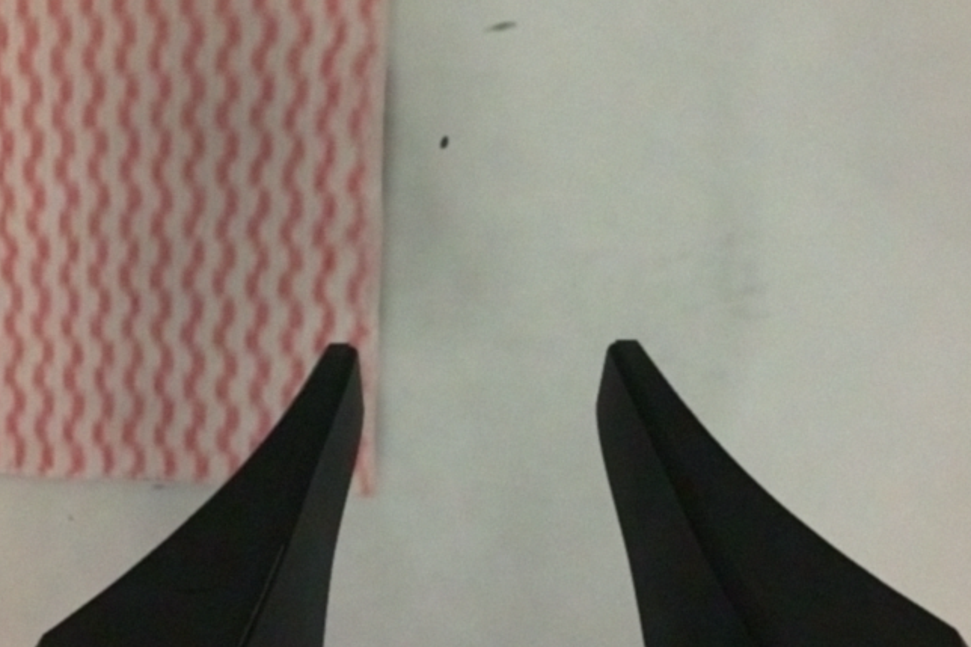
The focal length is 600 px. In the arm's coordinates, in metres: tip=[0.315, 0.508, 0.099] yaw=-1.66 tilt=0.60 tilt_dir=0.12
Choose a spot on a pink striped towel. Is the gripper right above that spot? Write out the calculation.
Pink striped towel: at (104, 294)
Spot straight below the gripper: (515, 313)
Error right in the picture ≈ -0.185 m
Error up in the picture ≈ 0.006 m
Picture right, in the arm's axes = (cos(yaw), sin(yaw)) = (cos(-1.66), sin(-1.66)) = (-0.089, -0.996)
Picture up, in the arm's axes = (-sin(yaw), cos(yaw)) = (0.996, -0.089)
Move = error right × picture right + error up × picture up = -0.185 × (-0.089, -0.996) + 0.006 × (0.996, -0.089) = (0.022, 0.184) m
New position = tip + move = (0.315, 0.508) + (0.022, 0.184) = (0.337, 0.692) m
Length of the move = √(0.022² + 0.184²) = 0.185 m
Lined up (within 0.02 m)? 0.185 ≥ 0.02, so no
